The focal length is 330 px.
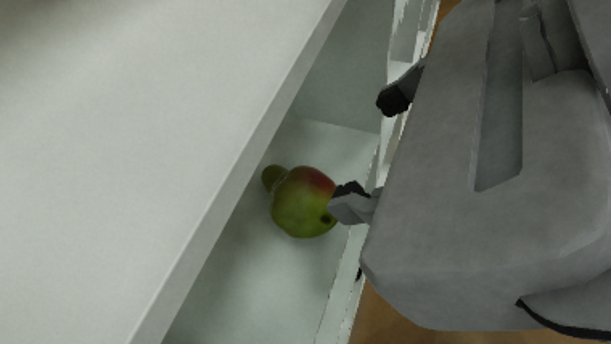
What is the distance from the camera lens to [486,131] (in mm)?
112

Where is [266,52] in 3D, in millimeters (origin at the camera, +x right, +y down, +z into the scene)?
(-12, -39, 106)

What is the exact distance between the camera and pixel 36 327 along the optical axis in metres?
0.07

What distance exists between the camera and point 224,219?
86mm

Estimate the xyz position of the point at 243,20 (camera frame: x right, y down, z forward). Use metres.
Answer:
(-0.021, -0.055, 0.117)

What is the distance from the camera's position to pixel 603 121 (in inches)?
3.27

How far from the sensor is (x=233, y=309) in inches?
11.80

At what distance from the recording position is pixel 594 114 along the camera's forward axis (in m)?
0.08

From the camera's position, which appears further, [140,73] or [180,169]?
[140,73]

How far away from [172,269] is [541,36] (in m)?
0.13

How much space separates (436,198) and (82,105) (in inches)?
4.43

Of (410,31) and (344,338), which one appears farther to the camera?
(344,338)

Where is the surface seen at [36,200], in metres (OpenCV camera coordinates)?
(-0.064, 0.006, 0.086)

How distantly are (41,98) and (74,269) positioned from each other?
0.06 metres

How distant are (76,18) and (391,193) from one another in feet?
0.45

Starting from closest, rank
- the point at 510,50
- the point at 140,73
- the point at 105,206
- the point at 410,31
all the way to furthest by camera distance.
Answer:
1. the point at 105,206
2. the point at 140,73
3. the point at 510,50
4. the point at 410,31

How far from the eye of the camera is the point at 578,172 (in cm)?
7.5

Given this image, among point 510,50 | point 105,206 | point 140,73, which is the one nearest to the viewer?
point 105,206

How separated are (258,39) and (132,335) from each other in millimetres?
89

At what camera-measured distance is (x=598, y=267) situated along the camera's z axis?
70mm

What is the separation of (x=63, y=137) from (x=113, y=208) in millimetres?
32

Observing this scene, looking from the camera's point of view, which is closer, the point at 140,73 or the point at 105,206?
the point at 105,206

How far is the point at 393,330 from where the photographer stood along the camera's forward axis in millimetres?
778
